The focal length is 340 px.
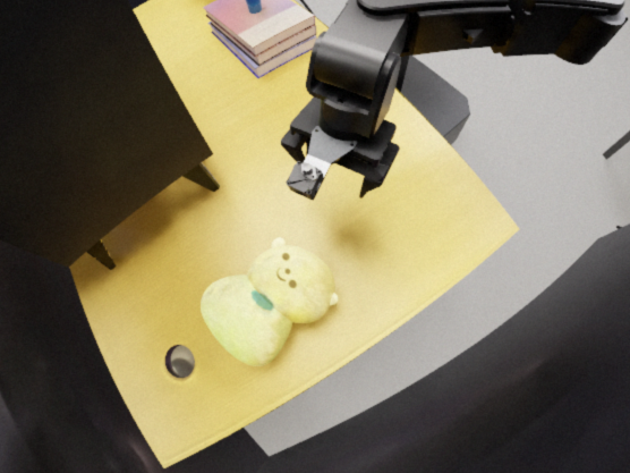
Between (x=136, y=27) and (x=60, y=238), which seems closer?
(x=136, y=27)

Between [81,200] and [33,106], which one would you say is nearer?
[33,106]

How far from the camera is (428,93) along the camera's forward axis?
127.6cm

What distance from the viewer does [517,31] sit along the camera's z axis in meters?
0.255

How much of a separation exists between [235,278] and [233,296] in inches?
1.30

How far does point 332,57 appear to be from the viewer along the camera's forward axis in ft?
0.868

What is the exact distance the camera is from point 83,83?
27.1 centimetres

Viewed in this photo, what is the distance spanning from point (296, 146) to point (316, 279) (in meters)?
0.197

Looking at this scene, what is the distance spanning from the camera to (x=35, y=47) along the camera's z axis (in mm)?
202

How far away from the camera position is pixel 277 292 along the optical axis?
47.0 centimetres

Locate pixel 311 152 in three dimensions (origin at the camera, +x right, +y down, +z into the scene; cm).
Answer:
(-0.4, -8.1, 32.6)

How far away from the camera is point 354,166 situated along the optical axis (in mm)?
354

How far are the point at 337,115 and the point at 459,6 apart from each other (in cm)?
16.0

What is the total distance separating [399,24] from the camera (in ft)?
0.837

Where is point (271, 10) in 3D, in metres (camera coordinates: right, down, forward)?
(-0.102, -0.507, 0.654)

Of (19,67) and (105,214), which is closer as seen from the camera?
(19,67)

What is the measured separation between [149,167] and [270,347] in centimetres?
30.7

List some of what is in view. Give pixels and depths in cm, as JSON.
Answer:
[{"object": "yellow plush toy", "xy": [283, 284], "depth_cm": 47.4}, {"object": "blue violet book", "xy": [311, 42], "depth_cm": 70.6}]
